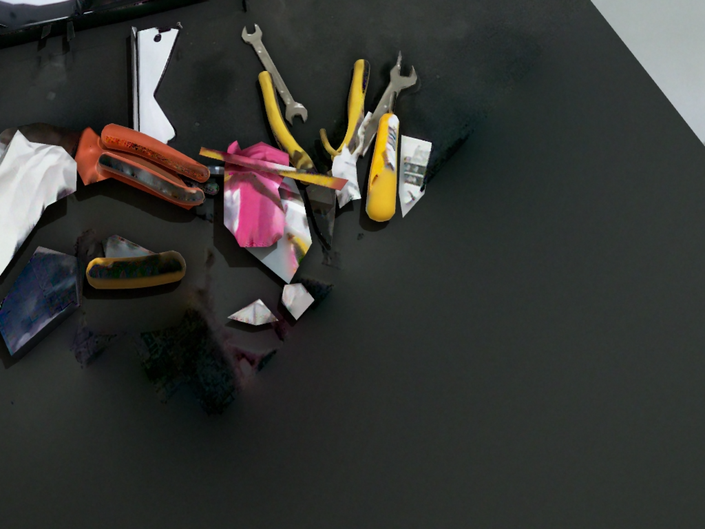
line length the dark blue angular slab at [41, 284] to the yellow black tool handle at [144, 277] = 0.099 meters
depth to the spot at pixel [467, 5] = 1.000 meters
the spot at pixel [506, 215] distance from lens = 0.943 meters
